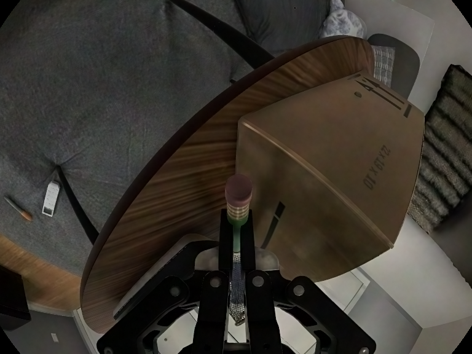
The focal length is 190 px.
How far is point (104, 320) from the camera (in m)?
0.17
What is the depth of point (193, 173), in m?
0.12
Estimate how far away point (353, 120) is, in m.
0.11
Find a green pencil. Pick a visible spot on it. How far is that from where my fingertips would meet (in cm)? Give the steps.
Where the fingertips would meet: pixel (236, 218), depth ≈ 11.8 cm
Green pencil: pixel (243, 185), depth ≈ 7.1 cm
Ahead = object depth - fingertip depth = 7.1 - 11.8 = -4.7 cm
Right of the fingertips ≈ 0.2 cm
Down from the fingertips ≈ -2.3 cm
Distance = √(ahead² + right² + down²) = √((-4.7)² + 0.2² + (-2.3)²) = 5.2 cm
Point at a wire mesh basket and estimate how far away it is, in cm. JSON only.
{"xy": [239, 322], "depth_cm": 20.7}
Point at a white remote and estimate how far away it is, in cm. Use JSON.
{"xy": [49, 203], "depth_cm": 41.5}
